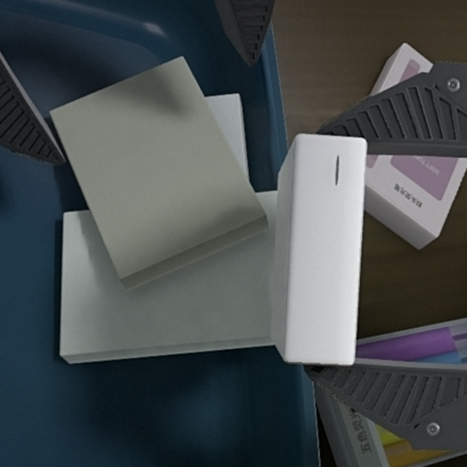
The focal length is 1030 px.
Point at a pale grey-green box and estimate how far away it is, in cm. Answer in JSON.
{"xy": [187, 204], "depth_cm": 50.1}
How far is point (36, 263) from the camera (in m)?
0.52
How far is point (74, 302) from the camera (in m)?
0.51
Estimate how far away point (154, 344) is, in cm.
49.5
